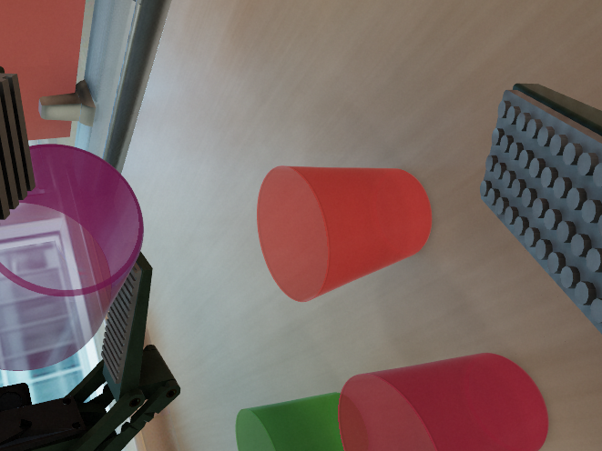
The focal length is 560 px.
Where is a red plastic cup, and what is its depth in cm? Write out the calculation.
Location: (474, 407)
Edges: (343, 446), (547, 411)
Span in the image = sqrt((547 - 343)^2 + (446 - 411)^2) = 207 px
Real span: about 10.3 cm
Depth = focal length * real span / span in the image = 560 * 10.3 / 207 = 27.9 cm
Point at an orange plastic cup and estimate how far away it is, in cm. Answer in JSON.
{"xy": [358, 231], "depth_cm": 29.2}
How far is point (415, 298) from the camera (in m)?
0.353
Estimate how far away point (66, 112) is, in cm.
85.6
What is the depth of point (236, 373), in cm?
65.4
